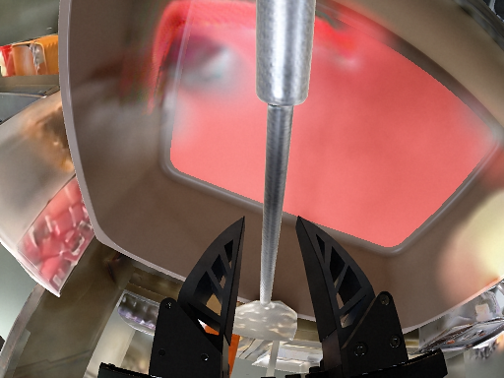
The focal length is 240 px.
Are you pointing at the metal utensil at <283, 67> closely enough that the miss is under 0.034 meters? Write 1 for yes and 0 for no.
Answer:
0
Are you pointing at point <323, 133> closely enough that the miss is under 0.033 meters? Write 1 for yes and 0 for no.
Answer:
0
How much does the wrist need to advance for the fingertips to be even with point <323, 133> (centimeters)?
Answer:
16.3 centimeters
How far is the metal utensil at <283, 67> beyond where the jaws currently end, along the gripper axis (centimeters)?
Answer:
0.7 centimeters
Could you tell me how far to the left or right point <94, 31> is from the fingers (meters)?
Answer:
left 0.131 meters
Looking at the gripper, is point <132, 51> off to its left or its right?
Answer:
left
